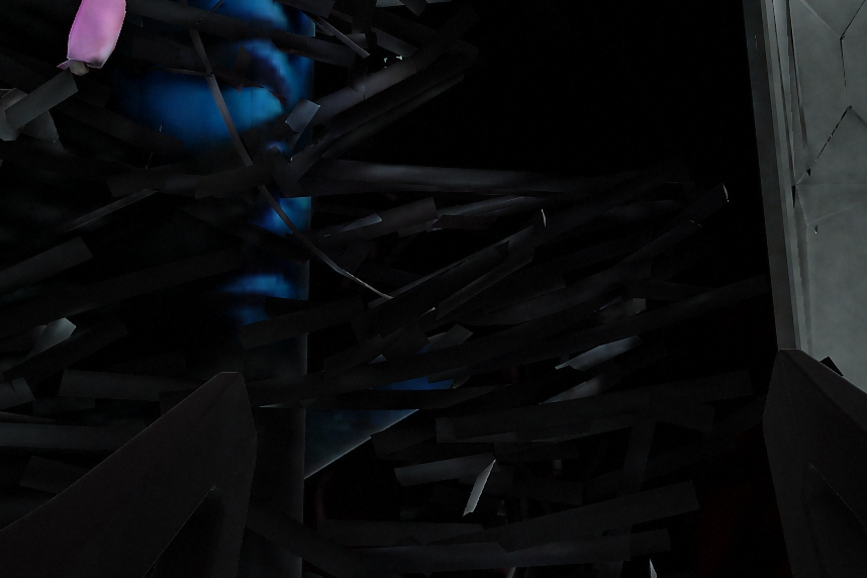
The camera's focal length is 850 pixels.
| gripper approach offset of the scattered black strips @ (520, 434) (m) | 0.12 |
